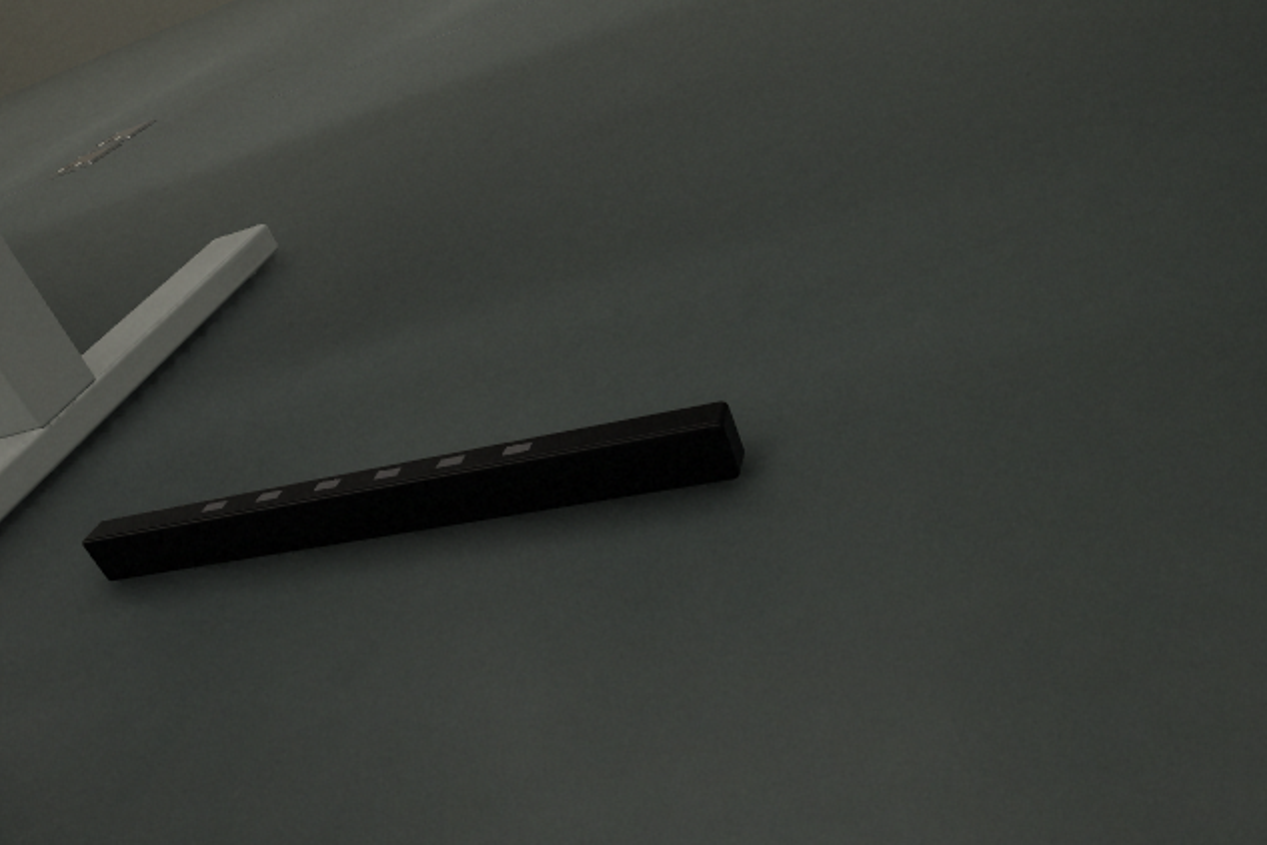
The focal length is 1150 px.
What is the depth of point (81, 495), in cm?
66.9
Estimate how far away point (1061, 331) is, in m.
0.432
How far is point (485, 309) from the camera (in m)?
0.678
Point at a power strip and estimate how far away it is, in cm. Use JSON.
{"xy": [293, 525], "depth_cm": 50.0}
